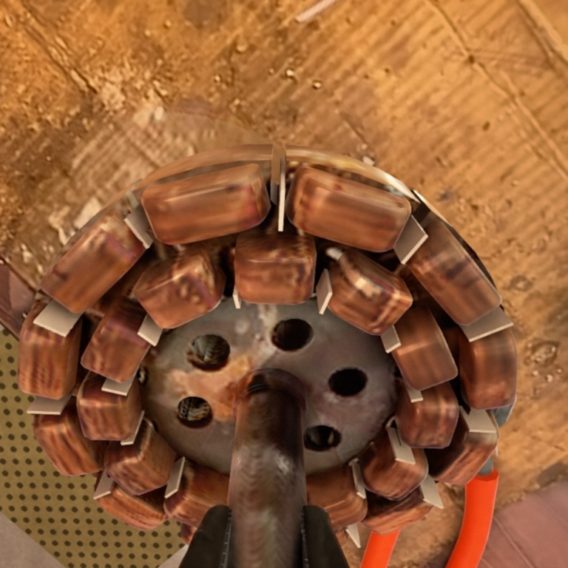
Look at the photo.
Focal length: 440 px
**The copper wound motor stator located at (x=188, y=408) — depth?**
About 5.1 inches.

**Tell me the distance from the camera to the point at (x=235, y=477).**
I'd say 3.6 inches.

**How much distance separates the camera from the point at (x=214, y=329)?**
The depth is 4.3 inches.

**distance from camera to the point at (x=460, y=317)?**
Estimated at 3.9 inches.

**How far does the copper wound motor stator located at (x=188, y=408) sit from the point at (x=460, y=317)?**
Just about 3.1 inches.

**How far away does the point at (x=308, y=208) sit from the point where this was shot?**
Estimated at 3.4 inches.

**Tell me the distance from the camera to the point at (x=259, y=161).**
Close to 3.6 inches.

